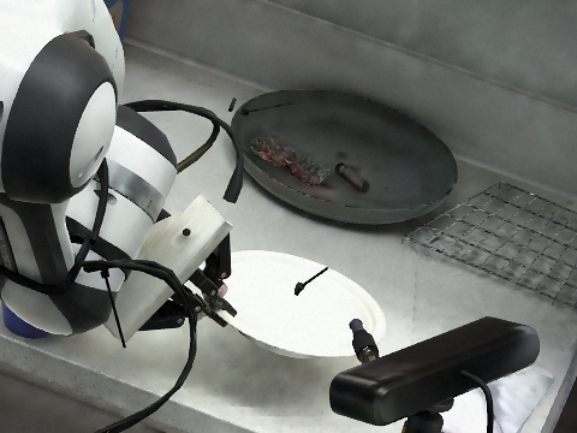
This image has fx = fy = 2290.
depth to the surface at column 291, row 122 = 2.58 meters
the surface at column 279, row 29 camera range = 2.61 meters
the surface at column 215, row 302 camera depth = 2.05 meters
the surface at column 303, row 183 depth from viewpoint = 2.47 meters
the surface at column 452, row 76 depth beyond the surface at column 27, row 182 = 1.17 meters
